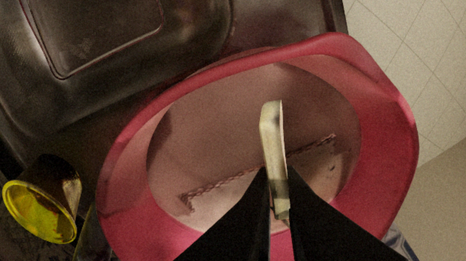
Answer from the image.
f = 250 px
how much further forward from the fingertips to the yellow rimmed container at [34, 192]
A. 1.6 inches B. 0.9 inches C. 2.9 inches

C

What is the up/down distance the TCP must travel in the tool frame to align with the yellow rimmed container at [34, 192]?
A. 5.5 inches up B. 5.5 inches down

B

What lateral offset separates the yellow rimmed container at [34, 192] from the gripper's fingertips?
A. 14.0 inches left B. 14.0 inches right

A

